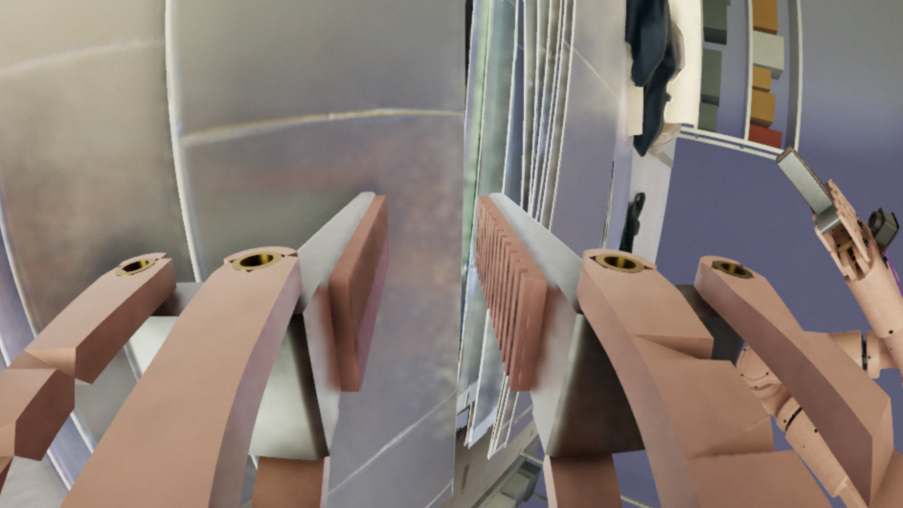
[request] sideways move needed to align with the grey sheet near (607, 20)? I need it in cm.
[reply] About 9.6 centimetres right.
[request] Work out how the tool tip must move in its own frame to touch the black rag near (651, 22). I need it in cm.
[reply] Move 18.2 centimetres right, 12.7 centimetres up and 22.0 centimetres forward.
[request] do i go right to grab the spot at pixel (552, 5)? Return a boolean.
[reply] true
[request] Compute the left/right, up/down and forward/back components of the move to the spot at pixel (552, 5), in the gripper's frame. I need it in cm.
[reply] Using the gripper's own axes, the move from the fingertips to the spot at pixel (552, 5) is 5.0 centimetres right, 8.1 centimetres up and 7.0 centimetres forward.
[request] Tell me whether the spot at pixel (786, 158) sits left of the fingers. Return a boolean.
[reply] false
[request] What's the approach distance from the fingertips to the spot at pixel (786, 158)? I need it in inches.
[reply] Around 6.3 inches to go.
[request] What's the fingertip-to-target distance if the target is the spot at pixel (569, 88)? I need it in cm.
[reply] roughly 10.1 centimetres
